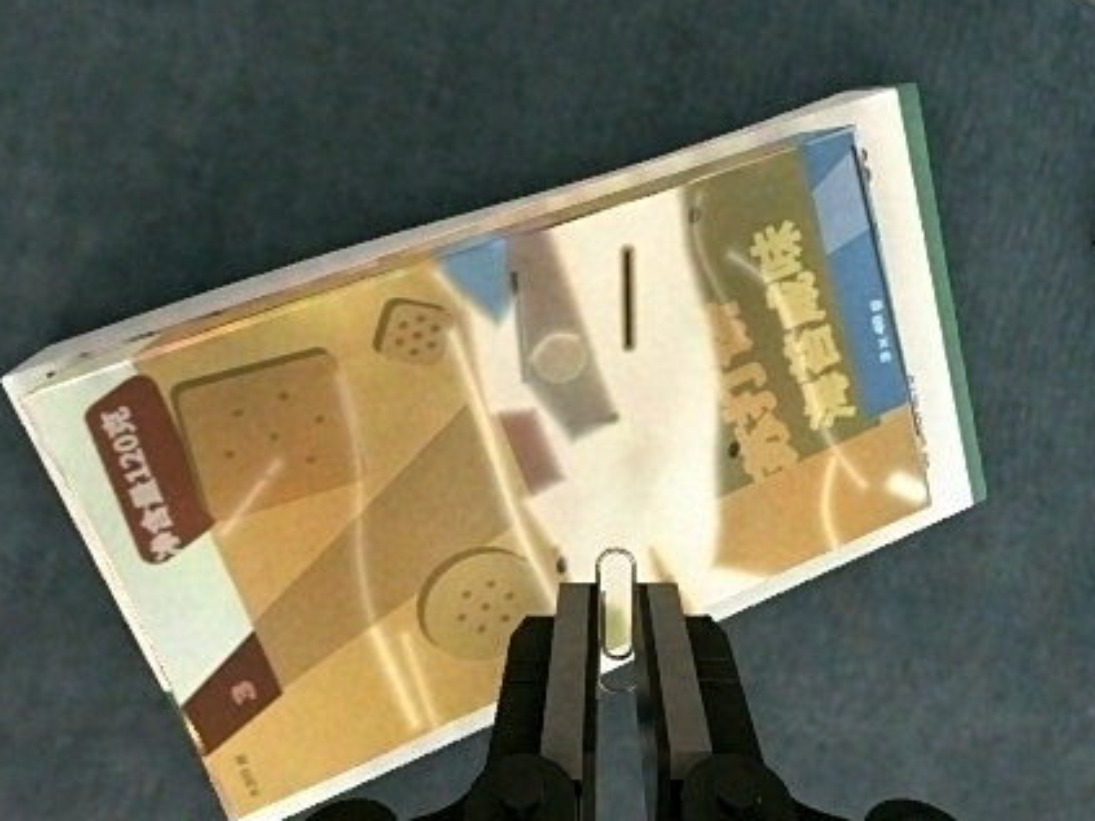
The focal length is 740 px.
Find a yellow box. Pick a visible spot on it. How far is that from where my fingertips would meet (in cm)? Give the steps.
Where the fingertips would meet: at (618, 658), depth ≈ 12.0 cm
Yellow box: at (327, 477), depth ≈ 13.3 cm
Forward = object depth - fingertip depth = 13.3 - 12.0 = 1.3 cm
Right of the fingertips ≈ -5.2 cm
Down from the fingertips ≈ -2.6 cm
Total distance = √(forward² + right² + down²) = √(1.3² + (-5.2)² + (-2.6)²) = 6.0 cm
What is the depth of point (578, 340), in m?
0.140
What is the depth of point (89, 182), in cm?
15.3
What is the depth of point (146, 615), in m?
0.129
